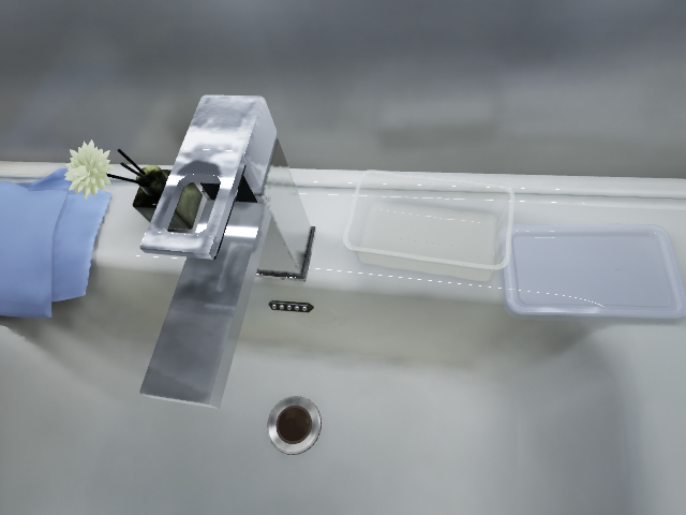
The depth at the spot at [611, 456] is 33.6 cm.
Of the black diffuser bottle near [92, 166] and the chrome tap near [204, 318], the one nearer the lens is the chrome tap.
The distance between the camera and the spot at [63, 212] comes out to 47.7 cm.
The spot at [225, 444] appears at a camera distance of 48.4 cm.
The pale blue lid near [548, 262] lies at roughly 38.0 cm from the camera.
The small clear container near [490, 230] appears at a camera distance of 40.6 cm.
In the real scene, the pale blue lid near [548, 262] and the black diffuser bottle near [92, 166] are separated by 37.8 cm, point to point.
